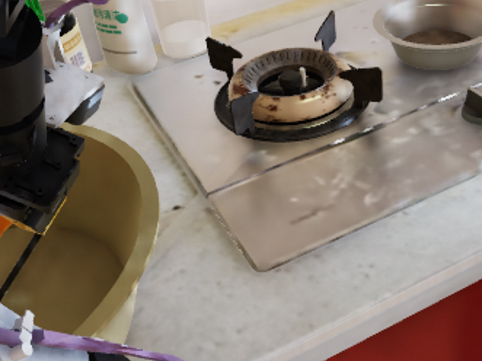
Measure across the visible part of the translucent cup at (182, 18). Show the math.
Real size ~ 7.2 cm
Edge pixels: (156, 25), (206, 12)
Size in the image = sqrt((206 - 156)**2 + (25 - 12)**2) = 52 px
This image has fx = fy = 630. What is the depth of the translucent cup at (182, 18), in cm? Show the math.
Distance from the camera = focal length * real size / size in the image = 630 * 7.2 / 52 = 87.2 cm
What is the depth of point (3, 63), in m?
0.325
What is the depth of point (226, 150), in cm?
69.6
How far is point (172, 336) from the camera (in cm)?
51.4
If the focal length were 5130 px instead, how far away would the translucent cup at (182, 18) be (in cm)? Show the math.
Distance from the camera = focal length * real size / size in the image = 5130 * 7.2 / 52 = 710.3 cm
